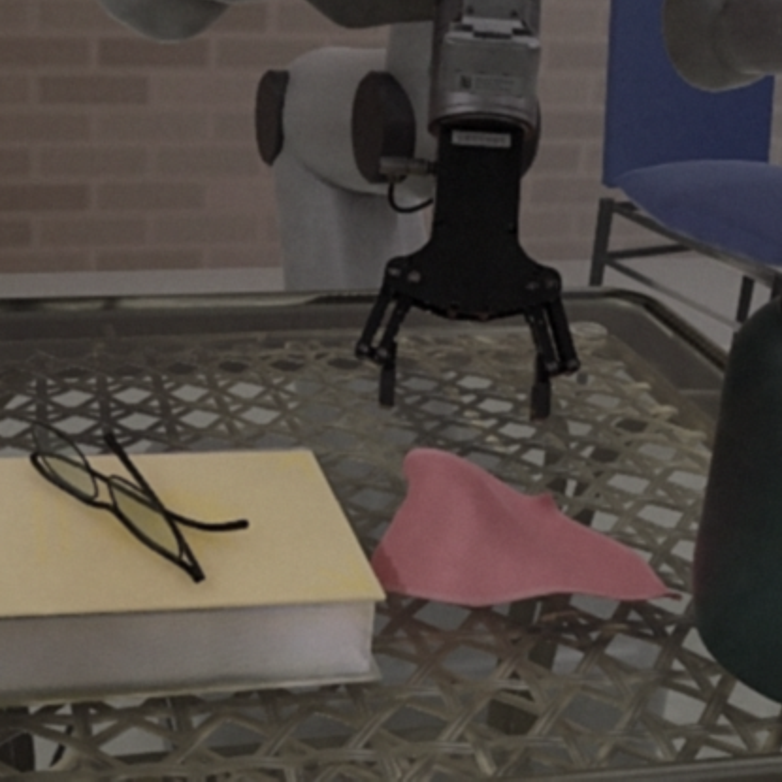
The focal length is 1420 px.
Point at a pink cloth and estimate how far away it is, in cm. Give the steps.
Pixel: (507, 553)
Edge pixels: (395, 515), (648, 599)
Size in pixels = √((648 − 395)² + (599 − 515)²) = 267 px
Actual size ≈ 13.2 cm
Distance from the camera = focal length × actual size / size in pixels = 1420 × 13.2 / 267 = 70.2 cm
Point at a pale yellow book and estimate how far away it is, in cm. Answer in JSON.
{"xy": [66, 577], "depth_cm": 63.2}
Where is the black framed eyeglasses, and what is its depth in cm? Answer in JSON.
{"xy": [142, 515], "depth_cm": 65.0}
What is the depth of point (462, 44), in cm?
61.3
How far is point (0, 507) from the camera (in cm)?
69.1
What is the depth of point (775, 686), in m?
0.640
